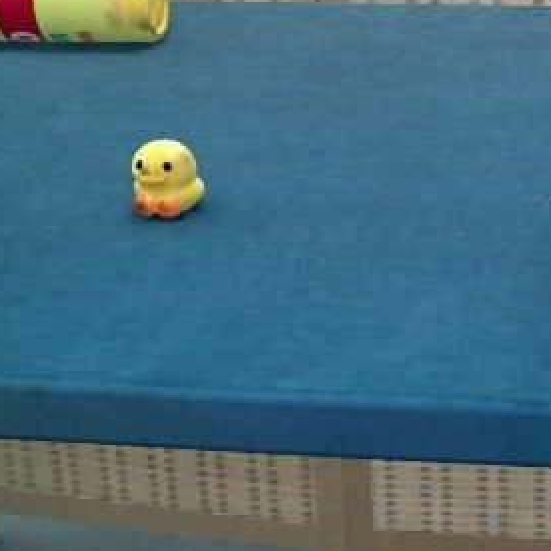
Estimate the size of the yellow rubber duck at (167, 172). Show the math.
True size ~ 3.7 cm
Edge pixels: (166, 140), (170, 216)
Size in the image = sqrt((170 - 166)**2 + (216 - 140)**2) = 76 px
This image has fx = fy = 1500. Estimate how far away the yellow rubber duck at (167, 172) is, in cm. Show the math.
Depth = focal length * true size / size in the image = 1500 * 3.7 / 76 = 73.0 cm
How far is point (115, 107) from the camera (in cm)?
93.2
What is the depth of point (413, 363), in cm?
58.4
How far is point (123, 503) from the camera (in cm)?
180.3
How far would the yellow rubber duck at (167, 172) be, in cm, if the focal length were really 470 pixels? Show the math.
Depth = focal length * true size / size in the image = 470 * 3.7 / 76 = 22.9 cm
